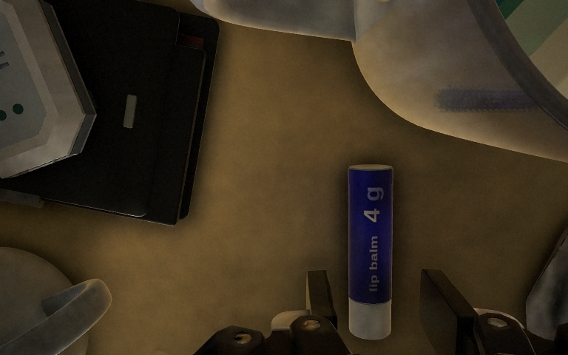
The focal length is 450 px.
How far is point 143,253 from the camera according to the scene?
188 mm

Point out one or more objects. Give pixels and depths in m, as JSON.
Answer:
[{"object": "blue lip balm tube", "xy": [364, 259], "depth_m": 0.170}]

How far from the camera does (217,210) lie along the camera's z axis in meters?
0.185

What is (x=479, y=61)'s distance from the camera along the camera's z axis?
0.064 metres

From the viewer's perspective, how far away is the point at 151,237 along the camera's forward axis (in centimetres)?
18.7

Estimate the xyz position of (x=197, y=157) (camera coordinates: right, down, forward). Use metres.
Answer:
(-0.034, -0.008, 0.178)

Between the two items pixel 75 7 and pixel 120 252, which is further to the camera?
pixel 120 252

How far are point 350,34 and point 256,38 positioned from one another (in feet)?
0.151

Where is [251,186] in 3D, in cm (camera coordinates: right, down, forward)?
(-1.4, 0.4, 18.4)

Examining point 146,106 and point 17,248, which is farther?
point 17,248

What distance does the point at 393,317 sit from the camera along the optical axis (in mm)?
190

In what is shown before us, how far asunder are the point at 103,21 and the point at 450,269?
0.545 ft

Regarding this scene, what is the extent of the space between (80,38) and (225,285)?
111mm

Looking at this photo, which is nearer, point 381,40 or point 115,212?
point 381,40

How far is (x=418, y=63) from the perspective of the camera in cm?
9.0

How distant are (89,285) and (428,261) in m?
0.130

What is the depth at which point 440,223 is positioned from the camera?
0.184 m

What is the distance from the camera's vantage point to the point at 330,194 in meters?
0.184
